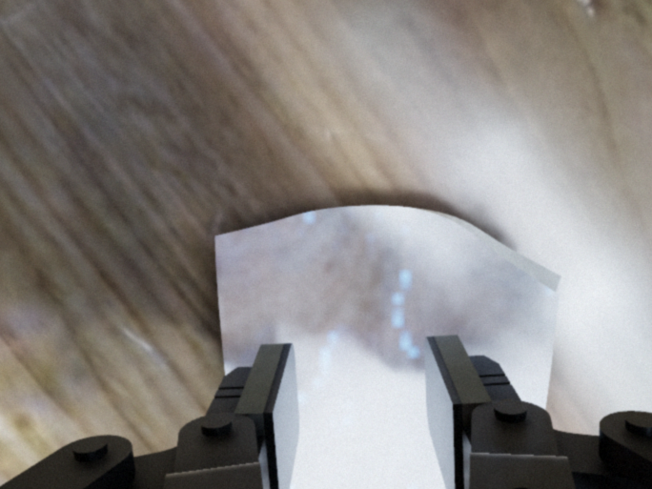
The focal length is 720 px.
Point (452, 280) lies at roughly 0.17 m from the camera.
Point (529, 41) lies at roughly 0.17 m from the camera.
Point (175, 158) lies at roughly 0.18 m from the camera.
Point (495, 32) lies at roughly 0.17 m from the camera.
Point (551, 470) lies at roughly 0.09 m from the camera.
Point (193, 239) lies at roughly 0.18 m from the camera.
